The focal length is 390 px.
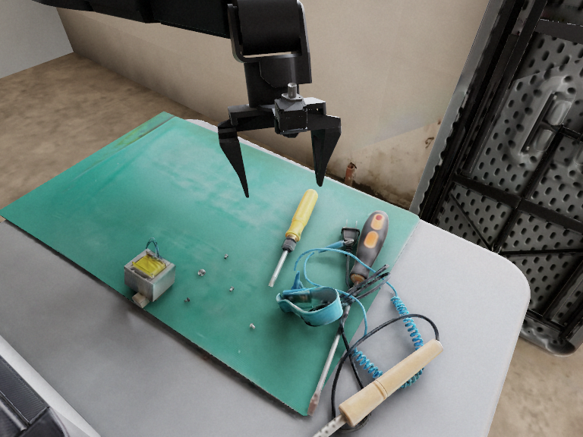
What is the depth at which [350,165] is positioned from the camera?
5.199ft

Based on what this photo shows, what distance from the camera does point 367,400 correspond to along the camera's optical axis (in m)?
0.343

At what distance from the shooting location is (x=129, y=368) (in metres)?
0.386

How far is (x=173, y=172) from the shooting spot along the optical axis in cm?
58.5

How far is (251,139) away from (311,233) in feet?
4.702

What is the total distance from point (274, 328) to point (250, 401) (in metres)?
0.076

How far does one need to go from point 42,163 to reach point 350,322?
5.791ft

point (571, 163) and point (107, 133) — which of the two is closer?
point (571, 163)

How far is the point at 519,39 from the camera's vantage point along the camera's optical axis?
2.912ft

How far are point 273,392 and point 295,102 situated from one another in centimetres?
26.9

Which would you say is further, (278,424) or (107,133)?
(107,133)

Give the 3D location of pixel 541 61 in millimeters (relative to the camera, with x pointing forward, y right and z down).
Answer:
(907, 598, -374)

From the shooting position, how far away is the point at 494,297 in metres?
0.445

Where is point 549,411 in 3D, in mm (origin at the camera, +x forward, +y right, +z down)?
(1036, 704, 527)

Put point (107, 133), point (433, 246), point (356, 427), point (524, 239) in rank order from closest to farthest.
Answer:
point (356, 427)
point (433, 246)
point (524, 239)
point (107, 133)

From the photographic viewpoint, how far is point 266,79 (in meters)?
0.387

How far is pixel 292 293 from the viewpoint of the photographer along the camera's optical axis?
0.418 meters
